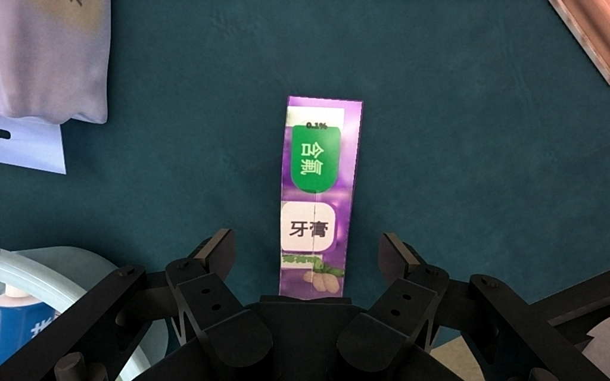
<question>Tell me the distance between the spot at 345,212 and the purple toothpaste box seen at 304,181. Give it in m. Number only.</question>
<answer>0.040</answer>
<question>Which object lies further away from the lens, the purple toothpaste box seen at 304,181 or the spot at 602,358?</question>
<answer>spot at 602,358</answer>
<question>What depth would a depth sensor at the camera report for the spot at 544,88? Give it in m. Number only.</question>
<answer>0.203</answer>
